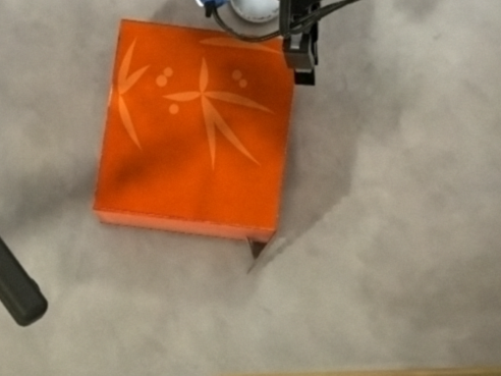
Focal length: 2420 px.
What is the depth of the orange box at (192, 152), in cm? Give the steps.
Physical span ≈ 22.3 cm
Edge pixels: (183, 233), (208, 29)
Span in pixels = √((208 - 183)² + (233 - 29)²) = 206 px
Distance = focal length × physical span / span in pixels = 2420 × 22.3 / 206 = 262.0 cm
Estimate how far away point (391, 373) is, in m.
2.639
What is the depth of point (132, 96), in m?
2.614
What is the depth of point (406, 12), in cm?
273.7
